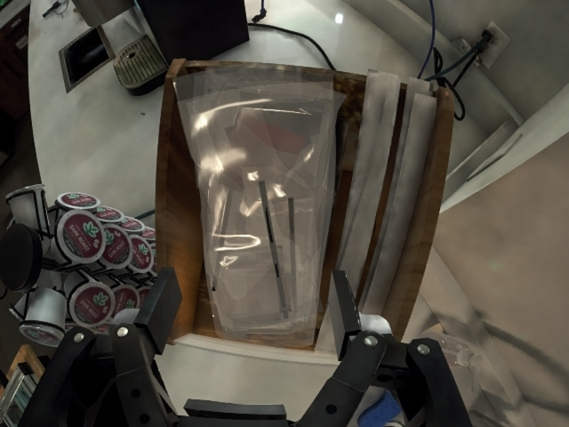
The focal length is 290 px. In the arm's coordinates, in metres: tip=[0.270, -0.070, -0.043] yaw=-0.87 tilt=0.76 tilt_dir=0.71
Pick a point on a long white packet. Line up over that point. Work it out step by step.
Long white packet: pixel (399, 216)
Spot straight below the gripper: (263, 277)
Error right in the picture ≈ 0.087 m
Error up in the picture ≈ 0.034 m
Picture right, in the arm's axes = (cos(yaw), sin(yaw)) = (cos(-0.87), sin(-0.87)) = (0.645, -0.764)
Picture up, in the arm's axes = (-sin(yaw), cos(yaw)) = (0.764, 0.645)
Move = error right × picture right + error up × picture up = 0.087 × (0.645, -0.764) + 0.034 × (0.764, 0.645) = (0.082, -0.045) m
New position = tip + move = (0.270, -0.070) + (0.082, -0.045) = (0.352, -0.115) m
Length of the move = √(0.082² + (-0.045)²) = 0.094 m
Lined up before moving (within 0.02 m)? 0.094 ≥ 0.02, so no
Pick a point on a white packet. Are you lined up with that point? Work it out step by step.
White packet: pixel (412, 84)
Spot straight below the gripper: (263, 277)
Error right in the picture ≈ 0.089 m
Error up in the picture ≈ 0.100 m
Picture right, in the arm's axes = (cos(yaw), sin(yaw)) = (cos(-0.87), sin(-0.87)) = (0.645, -0.764)
Picture up, in the arm's axes = (-sin(yaw), cos(yaw)) = (0.764, 0.645)
Move = error right × picture right + error up × picture up = 0.089 × (0.645, -0.764) + 0.100 × (0.764, 0.645) = (0.134, -0.003) m
New position = tip + move = (0.270, -0.070) + (0.134, -0.003) = (0.404, -0.073) m
Length of the move = √(0.134² + (-0.003)²) = 0.134 m
Lined up (within 0.02 m)? 0.134 ≥ 0.02, so no
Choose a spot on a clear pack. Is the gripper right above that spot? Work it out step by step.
Clear pack: pixel (289, 65)
Spot straight below the gripper: (263, 277)
Error right in the picture ≈ 0.017 m
Error up in the picture ≈ 0.107 m
Picture right, in the arm's axes = (cos(yaw), sin(yaw)) = (cos(-0.87), sin(-0.87)) = (0.645, -0.764)
Picture up, in the arm's axes = (-sin(yaw), cos(yaw)) = (0.764, 0.645)
Move = error right × picture right + error up × picture up = 0.017 × (0.645, -0.764) + 0.107 × (0.764, 0.645) = (0.093, 0.056) m
New position = tip + move = (0.270, -0.070) + (0.093, 0.056) = (0.363, -0.014) m
Length of the move = √(0.093² + 0.056²) = 0.109 m
Lined up (within 0.02 m)? 0.109 ≥ 0.02, so no
